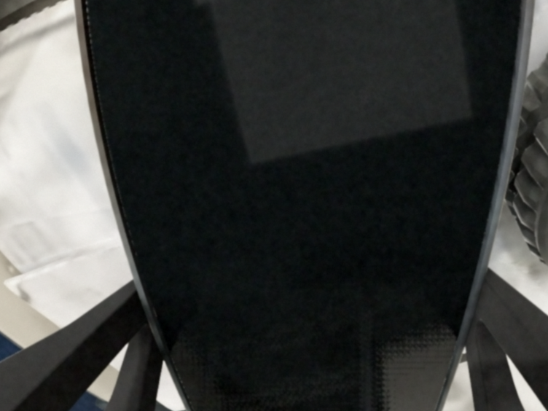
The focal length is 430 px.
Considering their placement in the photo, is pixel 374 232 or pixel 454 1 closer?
pixel 454 1

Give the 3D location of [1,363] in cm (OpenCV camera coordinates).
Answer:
(-5.0, 2.9, 6.4)

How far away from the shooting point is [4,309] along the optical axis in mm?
234

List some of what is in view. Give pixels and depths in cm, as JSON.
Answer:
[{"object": "black phone", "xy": [361, 85], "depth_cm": 6.6}]

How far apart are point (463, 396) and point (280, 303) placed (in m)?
0.724

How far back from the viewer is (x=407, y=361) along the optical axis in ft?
0.328

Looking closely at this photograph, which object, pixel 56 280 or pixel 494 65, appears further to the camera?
pixel 56 280

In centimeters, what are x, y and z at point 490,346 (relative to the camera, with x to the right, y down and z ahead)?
(4.9, 3.4, 8.7)

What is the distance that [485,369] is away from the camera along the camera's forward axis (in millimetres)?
84

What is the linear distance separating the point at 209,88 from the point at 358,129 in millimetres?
26

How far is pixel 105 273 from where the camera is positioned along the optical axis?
18.2 cm

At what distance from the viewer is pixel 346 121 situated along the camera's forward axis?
0.227 feet

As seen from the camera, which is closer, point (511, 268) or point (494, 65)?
point (494, 65)

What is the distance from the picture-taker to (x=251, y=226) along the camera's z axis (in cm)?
8.2

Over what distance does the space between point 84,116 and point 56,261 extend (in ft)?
0.271

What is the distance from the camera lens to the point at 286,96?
6.8 centimetres

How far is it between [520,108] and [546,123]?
0.155ft

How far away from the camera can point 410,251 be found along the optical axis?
8.2 cm
